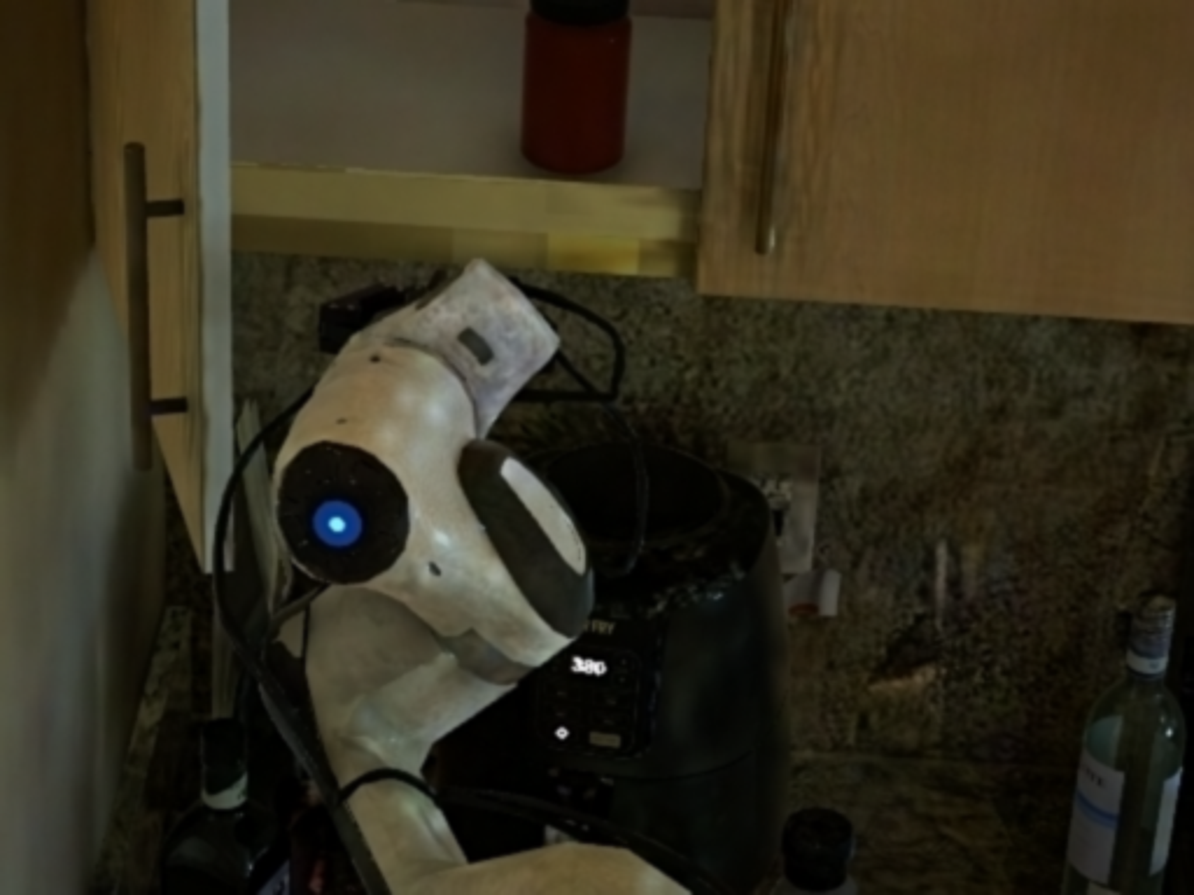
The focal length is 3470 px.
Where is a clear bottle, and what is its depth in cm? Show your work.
Position in the image: (1120, 733)
Edge pixels: (1080, 755), (1182, 770)
Size in pixels = √((1182 − 1080)² + (770 − 755)²) = 103 px
True size ≈ 7.6 cm
Depth = focal length × true size ÷ size in pixels = 3470 × 7.6 ÷ 103 = 256.0 cm
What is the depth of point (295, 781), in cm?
260.2
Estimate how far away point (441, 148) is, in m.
2.34
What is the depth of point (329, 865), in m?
2.63
